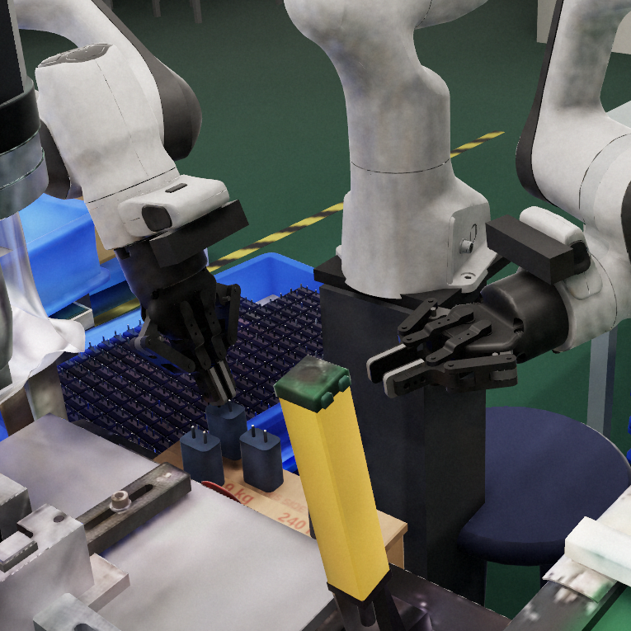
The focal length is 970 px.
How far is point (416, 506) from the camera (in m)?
1.135
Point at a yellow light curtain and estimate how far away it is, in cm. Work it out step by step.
Pixel: (345, 510)
Endpoints: (306, 501), (371, 485)
Apparent span = sqrt((371 - 306)^2 + (501 - 485)^2) = 67 px
Real span ≈ 4.1 cm
Depth = focal length * real span / apparent span = 970 * 4.1 / 67 = 59.4 cm
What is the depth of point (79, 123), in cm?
83.3
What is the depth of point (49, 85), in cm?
83.9
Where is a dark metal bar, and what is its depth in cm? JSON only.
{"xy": [109, 516], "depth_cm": 73.4}
